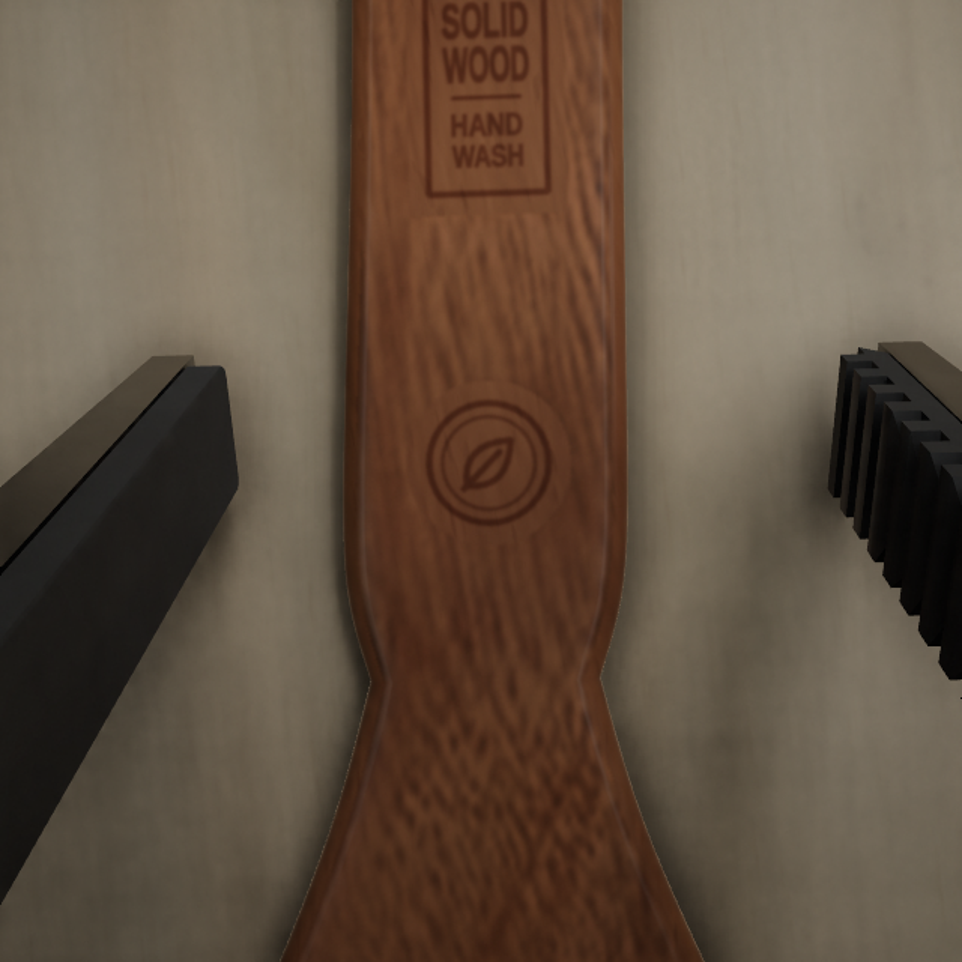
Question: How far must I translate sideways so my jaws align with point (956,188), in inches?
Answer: Right 1.6 inches.

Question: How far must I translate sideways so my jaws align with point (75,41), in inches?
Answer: Left 1.8 inches.

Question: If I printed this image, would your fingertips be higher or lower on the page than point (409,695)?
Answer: Higher.

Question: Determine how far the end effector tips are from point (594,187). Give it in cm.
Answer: 2.2 centimeters.

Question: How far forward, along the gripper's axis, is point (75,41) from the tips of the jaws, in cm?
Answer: 2.8 centimeters.

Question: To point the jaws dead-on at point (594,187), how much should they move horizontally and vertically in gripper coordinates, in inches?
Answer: Right 0.2 inches and up 0.7 inches.

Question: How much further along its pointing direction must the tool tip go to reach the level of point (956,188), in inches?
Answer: 0.8 inches.

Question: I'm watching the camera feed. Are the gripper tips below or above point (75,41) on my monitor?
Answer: Below.

